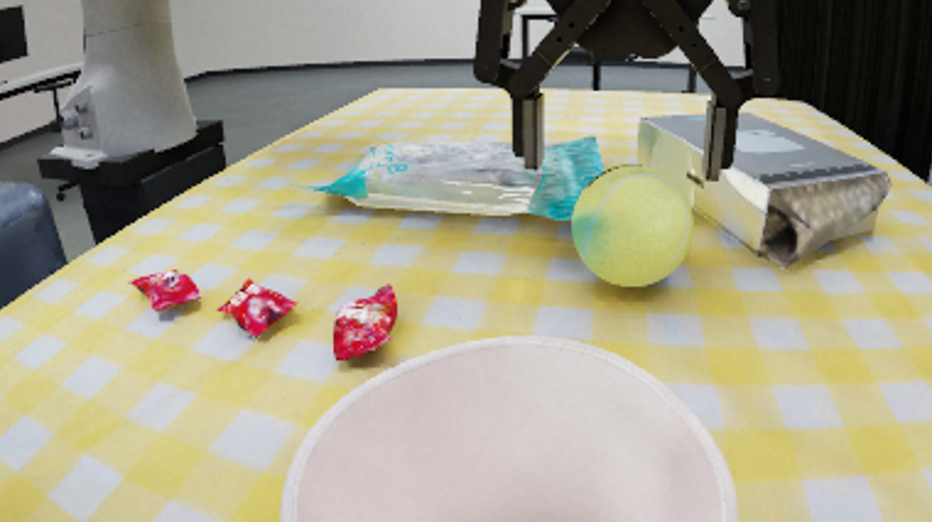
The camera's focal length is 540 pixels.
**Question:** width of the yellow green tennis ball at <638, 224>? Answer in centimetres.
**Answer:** 6.3

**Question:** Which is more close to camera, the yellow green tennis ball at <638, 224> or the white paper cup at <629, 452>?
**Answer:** white paper cup

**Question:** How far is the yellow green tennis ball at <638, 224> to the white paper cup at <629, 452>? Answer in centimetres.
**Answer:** 15.8

